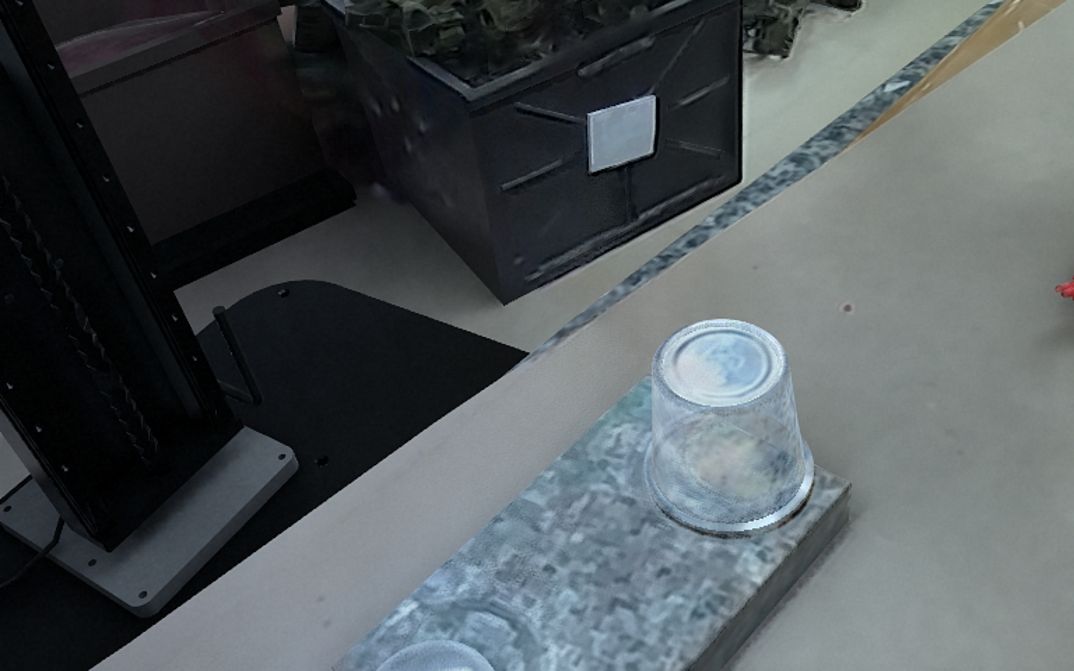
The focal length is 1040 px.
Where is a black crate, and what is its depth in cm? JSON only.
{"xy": [530, 192], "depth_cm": 138.7}
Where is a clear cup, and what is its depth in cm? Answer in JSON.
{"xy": [725, 442], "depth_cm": 21.2}
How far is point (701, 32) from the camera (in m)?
1.402
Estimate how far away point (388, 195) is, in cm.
170.9
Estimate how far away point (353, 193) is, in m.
1.680
